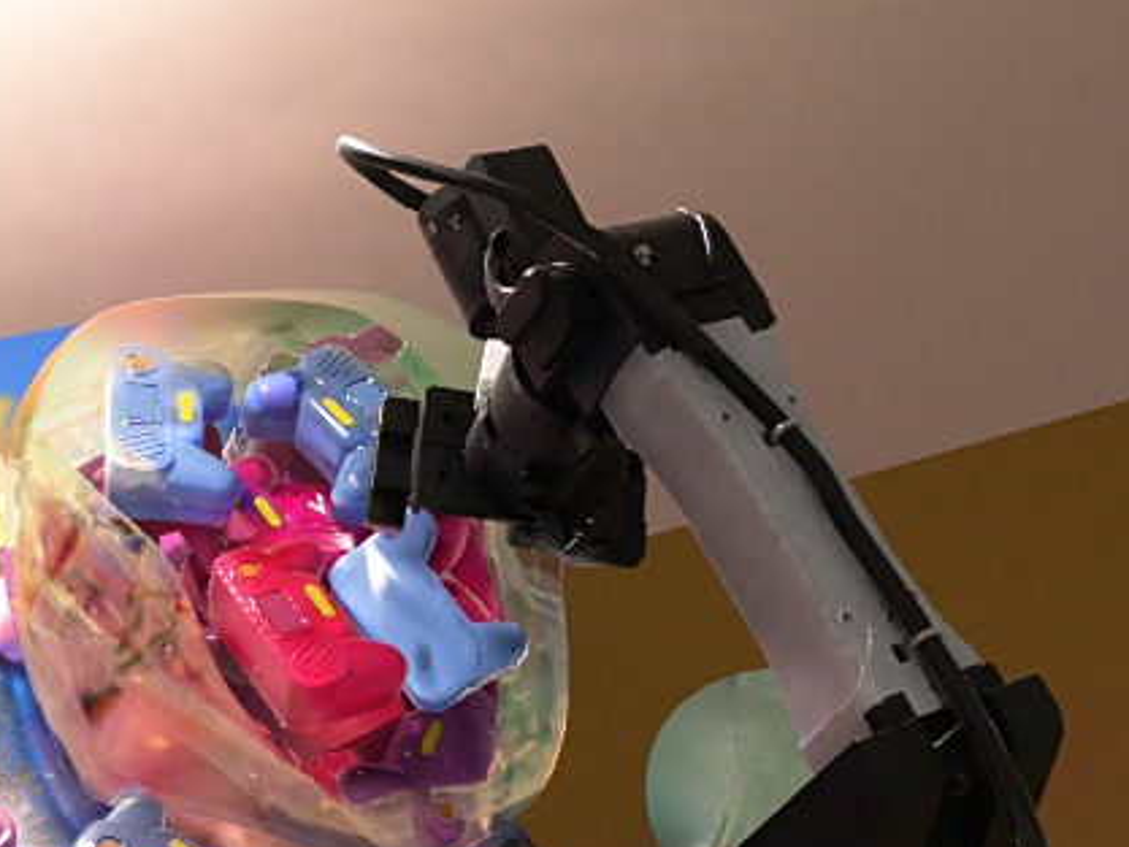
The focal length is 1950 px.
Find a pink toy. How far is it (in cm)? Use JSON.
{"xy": [299, 637], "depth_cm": 107.4}
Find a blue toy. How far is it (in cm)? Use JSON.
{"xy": [190, 485], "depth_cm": 111.3}
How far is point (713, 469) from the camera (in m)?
0.74
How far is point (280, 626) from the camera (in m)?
1.07
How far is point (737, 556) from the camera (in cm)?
74.4
